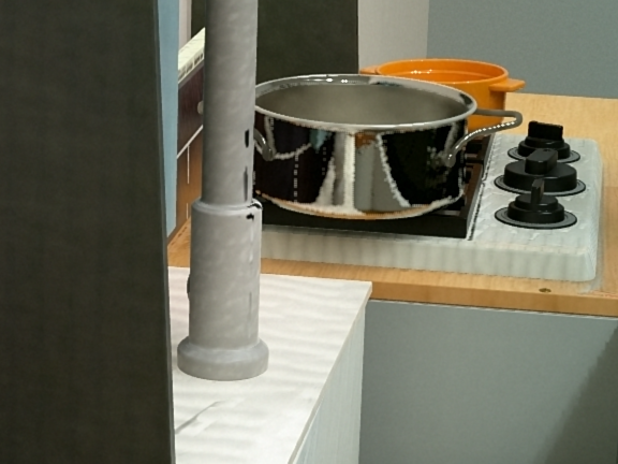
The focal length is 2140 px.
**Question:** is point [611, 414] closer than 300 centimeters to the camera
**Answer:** yes

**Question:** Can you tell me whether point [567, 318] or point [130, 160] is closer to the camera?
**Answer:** point [130, 160]

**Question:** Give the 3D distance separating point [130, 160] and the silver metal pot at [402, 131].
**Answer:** approximately 39 centimeters

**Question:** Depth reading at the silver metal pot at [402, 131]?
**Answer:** approximately 124 centimeters

